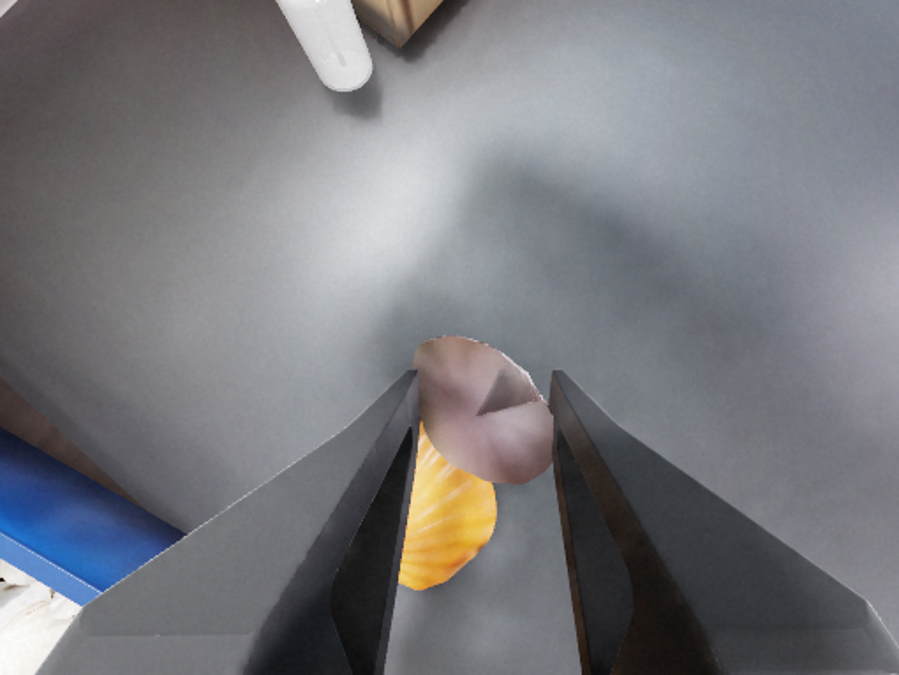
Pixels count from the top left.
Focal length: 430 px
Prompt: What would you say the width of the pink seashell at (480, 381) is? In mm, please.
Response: 33 mm

